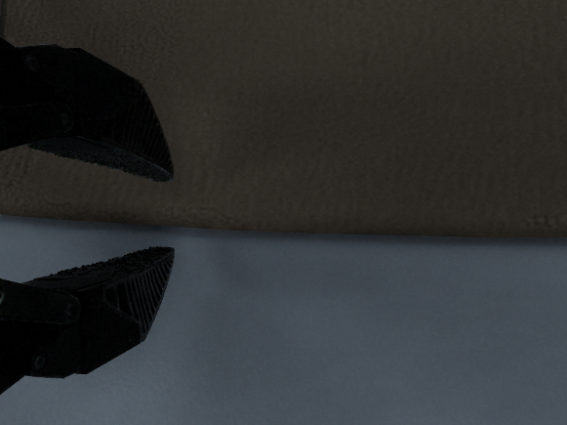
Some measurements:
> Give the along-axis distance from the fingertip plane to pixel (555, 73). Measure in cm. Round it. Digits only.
3
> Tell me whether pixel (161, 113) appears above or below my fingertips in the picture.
above
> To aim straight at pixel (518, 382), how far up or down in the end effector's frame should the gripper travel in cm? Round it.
down by 8
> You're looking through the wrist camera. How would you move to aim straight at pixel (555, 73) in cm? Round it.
right by 19 / up by 7
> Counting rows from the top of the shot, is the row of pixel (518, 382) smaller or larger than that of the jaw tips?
larger
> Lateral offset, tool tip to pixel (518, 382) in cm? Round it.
right by 16
